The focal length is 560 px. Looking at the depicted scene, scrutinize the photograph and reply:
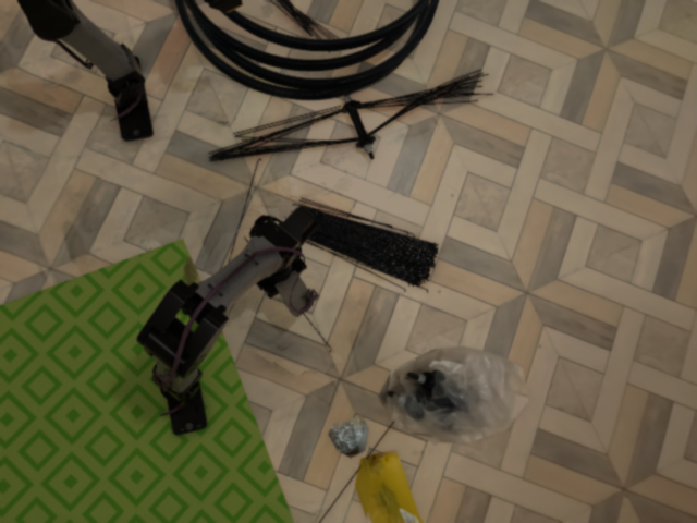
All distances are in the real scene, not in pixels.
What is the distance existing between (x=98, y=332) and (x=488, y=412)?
0.857m

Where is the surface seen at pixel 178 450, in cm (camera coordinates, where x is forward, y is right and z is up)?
(116.2, -35.5, -39.4)

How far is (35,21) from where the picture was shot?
34.79 inches

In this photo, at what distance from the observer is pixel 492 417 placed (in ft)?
4.012

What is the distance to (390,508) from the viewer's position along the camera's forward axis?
117.2 centimetres

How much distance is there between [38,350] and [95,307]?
0.462 feet

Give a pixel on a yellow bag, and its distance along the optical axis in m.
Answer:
[393,499], 1.171 m

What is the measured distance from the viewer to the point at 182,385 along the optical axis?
3.289ft

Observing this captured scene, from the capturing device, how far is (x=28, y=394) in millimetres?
1157

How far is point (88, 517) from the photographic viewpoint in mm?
1125

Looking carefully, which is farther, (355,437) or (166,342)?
(355,437)

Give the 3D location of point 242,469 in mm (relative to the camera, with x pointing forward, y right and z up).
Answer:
(1167, -222, -435)

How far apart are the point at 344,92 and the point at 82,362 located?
0.836 meters

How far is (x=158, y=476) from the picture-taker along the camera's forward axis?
1151mm

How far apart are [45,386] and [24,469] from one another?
6.52 inches

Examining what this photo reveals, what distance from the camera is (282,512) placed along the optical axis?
1.161m

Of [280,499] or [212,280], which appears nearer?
[212,280]
